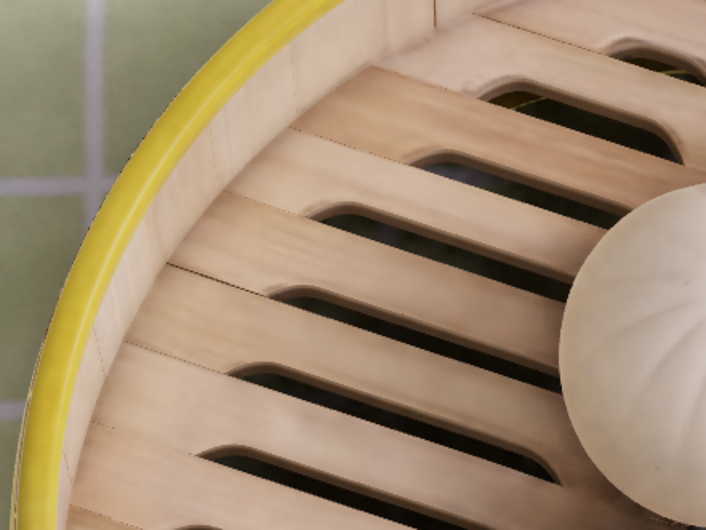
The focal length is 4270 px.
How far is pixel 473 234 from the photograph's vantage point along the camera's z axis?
65.8 centimetres

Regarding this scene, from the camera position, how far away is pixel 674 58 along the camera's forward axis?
671 millimetres

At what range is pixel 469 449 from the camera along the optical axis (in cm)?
67.4

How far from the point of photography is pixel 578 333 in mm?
625

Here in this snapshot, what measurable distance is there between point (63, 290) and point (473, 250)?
0.076 metres

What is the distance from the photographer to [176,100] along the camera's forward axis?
0.626 metres

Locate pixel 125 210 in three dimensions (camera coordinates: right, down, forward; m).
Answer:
(-0.033, -0.008, 0.619)

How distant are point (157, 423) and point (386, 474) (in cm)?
3.6

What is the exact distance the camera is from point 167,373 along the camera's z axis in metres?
0.652

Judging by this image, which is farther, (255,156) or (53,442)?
(255,156)

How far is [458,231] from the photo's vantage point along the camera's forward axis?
65.9cm

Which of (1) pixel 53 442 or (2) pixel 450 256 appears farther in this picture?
(2) pixel 450 256

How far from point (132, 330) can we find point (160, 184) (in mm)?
38

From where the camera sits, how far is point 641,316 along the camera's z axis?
2.022ft

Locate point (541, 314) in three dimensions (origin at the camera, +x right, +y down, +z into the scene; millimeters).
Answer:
(29, 8, 653)

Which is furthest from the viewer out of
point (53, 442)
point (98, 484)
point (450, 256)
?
point (450, 256)

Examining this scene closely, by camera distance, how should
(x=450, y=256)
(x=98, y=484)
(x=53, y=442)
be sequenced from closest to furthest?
1. (x=53, y=442)
2. (x=98, y=484)
3. (x=450, y=256)

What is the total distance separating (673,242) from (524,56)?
2.42 inches

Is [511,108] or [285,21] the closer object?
[285,21]

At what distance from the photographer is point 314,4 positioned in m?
0.631

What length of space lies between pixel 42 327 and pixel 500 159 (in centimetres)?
8.0

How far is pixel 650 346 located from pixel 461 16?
0.082 m

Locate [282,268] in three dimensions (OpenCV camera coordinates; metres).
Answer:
(-0.011, 0.000, 0.658)
